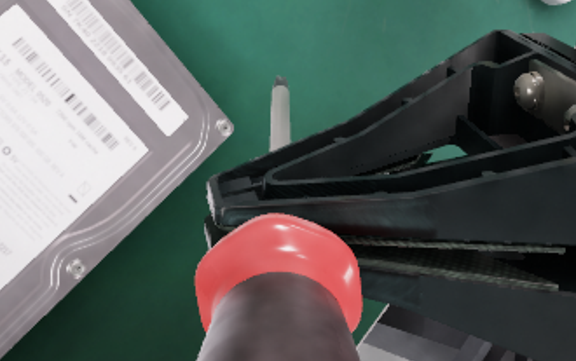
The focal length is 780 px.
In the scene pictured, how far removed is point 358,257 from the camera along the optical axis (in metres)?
0.139

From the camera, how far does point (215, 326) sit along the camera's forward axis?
10.7 cm

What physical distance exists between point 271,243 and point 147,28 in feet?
0.592

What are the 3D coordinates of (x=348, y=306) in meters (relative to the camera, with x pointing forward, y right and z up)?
(0.122, 0.009, -0.020)

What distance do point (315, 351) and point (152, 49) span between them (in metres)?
0.204

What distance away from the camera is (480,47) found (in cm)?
17.7

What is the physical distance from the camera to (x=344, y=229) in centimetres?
13.7

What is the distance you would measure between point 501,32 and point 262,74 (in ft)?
0.536

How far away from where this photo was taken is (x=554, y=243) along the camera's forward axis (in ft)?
0.433

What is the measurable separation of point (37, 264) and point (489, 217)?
0.585ft

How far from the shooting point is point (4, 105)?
258mm

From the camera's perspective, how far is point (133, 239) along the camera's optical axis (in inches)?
12.03

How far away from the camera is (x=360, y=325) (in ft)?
1.160

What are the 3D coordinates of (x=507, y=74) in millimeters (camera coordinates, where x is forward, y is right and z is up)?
(163, 46, 22)
